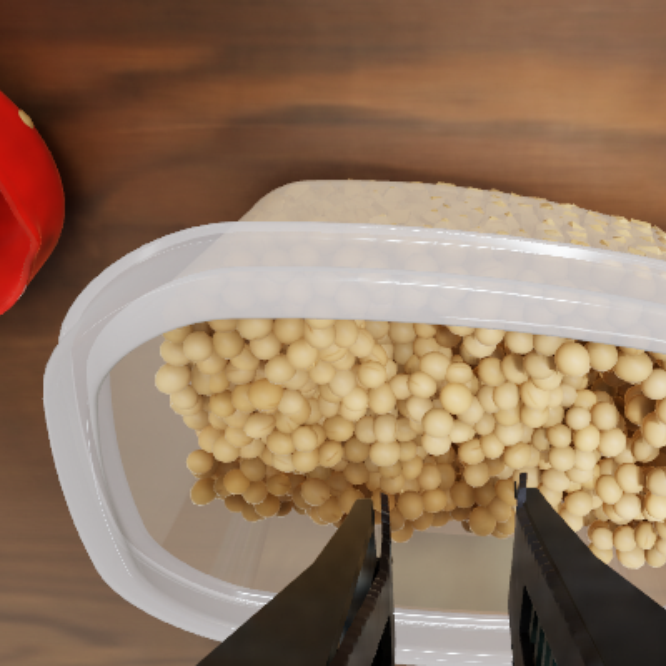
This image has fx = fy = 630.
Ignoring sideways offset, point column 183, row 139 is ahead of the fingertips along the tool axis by 5.5 centimeters.
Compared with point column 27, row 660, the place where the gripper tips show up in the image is higher.
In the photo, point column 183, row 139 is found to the left of the gripper.
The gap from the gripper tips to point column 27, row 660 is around 31.9 centimeters.
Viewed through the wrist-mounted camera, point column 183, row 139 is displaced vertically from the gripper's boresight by 7.0 centimeters up.
